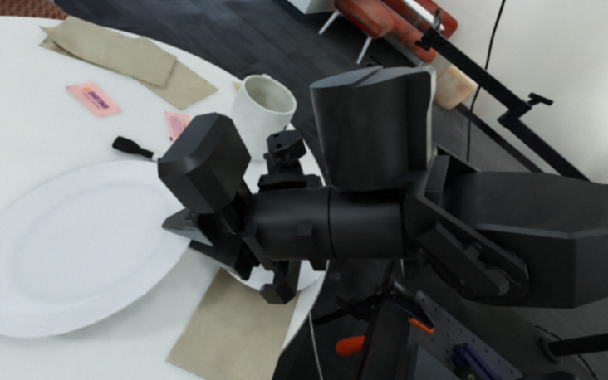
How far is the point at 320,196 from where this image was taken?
7.45 inches

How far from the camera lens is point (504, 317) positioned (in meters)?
0.509

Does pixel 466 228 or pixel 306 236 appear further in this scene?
pixel 306 236

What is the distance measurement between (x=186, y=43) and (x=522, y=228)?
6.921ft

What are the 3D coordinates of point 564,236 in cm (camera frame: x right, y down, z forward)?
(11.2, 2.0, 11.4)

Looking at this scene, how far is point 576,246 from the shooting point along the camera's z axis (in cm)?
11.4

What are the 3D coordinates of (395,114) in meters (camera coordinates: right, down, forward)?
(0.047, -0.039, 0.136)

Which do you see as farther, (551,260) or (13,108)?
(13,108)

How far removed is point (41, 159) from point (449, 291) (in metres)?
0.626

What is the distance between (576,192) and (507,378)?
0.429 meters

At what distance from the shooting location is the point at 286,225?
0.614ft

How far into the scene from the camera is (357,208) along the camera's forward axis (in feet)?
0.574

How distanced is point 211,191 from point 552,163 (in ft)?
2.023

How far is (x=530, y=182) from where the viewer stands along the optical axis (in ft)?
0.493

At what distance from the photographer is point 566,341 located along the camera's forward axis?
0.481 metres

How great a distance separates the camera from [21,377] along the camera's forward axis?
0.207 meters

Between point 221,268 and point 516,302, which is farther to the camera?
point 221,268

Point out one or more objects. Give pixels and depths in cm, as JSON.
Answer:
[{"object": "brown paper", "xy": [154, 62], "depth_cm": 47.0}, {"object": "pink packet", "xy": [85, 91], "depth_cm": 37.3}]
